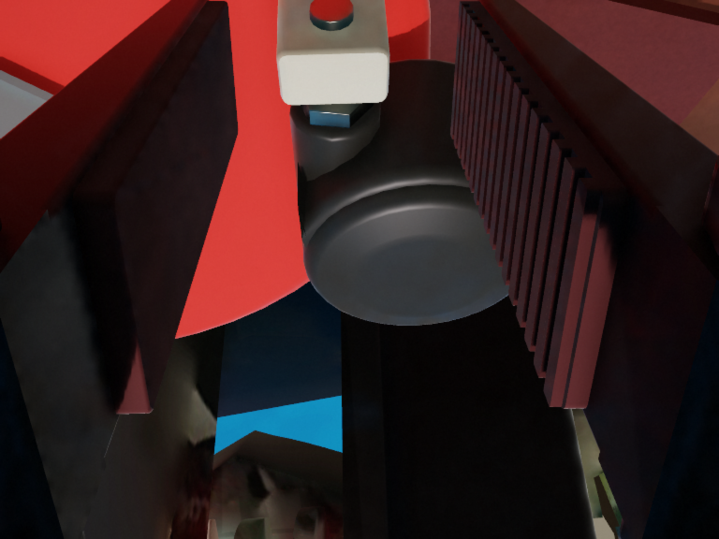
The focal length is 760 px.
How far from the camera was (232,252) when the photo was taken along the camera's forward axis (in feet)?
0.738

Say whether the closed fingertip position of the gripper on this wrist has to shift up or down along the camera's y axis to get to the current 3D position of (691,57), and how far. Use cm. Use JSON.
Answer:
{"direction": "up", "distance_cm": 16.6}

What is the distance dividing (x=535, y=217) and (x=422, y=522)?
475 mm

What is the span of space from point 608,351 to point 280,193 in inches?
5.91

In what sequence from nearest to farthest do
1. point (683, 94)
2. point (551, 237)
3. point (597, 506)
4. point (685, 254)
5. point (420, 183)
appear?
point (685, 254), point (551, 237), point (420, 183), point (683, 94), point (597, 506)

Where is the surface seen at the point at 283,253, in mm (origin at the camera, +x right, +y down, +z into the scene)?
(-23, -5, 226)

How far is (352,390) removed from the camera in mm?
670

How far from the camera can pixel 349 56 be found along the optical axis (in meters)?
0.126

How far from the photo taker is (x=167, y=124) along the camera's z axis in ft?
0.240

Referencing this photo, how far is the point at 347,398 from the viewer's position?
2.245 feet

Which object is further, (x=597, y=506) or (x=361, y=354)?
(x=597, y=506)

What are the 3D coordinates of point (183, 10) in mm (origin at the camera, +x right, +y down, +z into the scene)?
(-24, -35, 104)

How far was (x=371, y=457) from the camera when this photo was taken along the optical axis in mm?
584

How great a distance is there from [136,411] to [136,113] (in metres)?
0.027

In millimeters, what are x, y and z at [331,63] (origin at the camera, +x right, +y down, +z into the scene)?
(-5, -34, 126)

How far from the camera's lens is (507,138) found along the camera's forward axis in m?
0.085

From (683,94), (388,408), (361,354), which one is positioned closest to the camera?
(388,408)

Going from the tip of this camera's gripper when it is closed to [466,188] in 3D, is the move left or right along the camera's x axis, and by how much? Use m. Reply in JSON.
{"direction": "right", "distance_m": 0.022}

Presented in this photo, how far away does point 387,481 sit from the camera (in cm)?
53.7

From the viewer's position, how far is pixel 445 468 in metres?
0.539

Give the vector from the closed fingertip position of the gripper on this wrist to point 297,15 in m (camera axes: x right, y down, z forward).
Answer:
(-0.008, -0.013, 0.011)

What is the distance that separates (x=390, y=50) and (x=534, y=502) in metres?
0.450

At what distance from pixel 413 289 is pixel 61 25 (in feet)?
0.300

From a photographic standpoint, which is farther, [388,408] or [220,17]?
[388,408]

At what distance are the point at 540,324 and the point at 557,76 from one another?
0.087 ft

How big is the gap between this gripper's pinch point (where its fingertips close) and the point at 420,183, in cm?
3.0

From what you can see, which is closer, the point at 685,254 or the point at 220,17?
the point at 685,254
